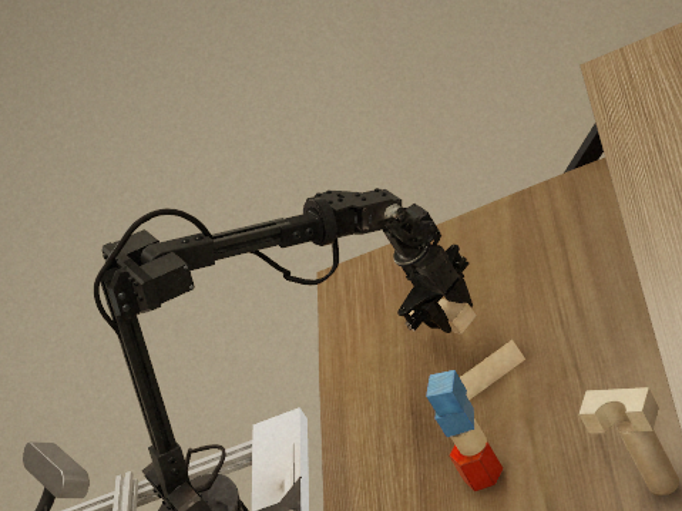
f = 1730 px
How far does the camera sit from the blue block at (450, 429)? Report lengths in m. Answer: 1.69 meters
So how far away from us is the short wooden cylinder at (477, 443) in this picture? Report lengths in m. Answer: 1.70 meters
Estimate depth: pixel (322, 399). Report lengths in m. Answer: 1.94 meters
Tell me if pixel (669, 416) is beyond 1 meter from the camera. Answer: yes
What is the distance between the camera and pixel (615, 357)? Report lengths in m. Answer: 1.78 meters
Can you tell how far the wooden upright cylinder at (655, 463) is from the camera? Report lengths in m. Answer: 1.59 meters
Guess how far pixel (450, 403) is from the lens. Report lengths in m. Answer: 1.67 meters
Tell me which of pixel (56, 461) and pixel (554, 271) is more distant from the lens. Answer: pixel (554, 271)
